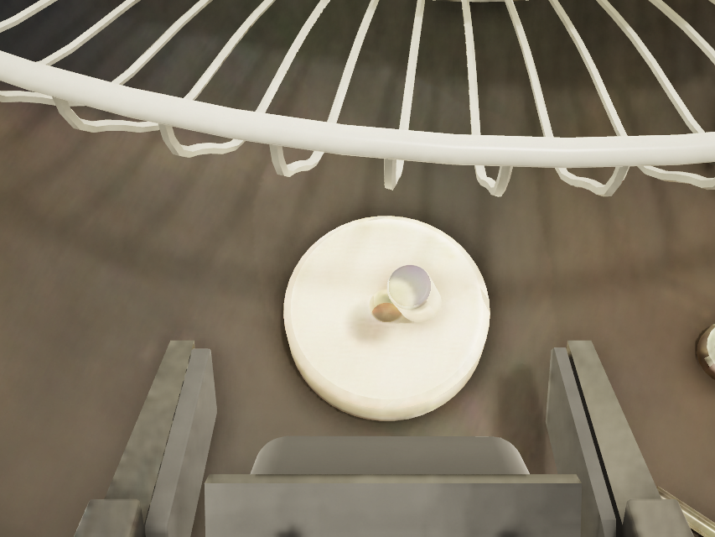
<question>Find how much deeper the cream disc seen at <411, 304> is than the spot at pixel <189, 407> in this image.</question>
<answer>0.9 inches</answer>
<question>What depth would a depth sensor at the camera report for the spot at pixel <336, 322>?</question>
<answer>7.6 inches</answer>
<question>Which is at a greater distance from the camera, the spot at pixel <430, 38> or the spot at pixel <62, 471>?</question>
<answer>The spot at pixel <430, 38></answer>
<question>What is the distance between the cream disc seen at <411, 304> and the spot at pixel <623, 273>, measured point to point?</question>
<answer>2.2 inches</answer>
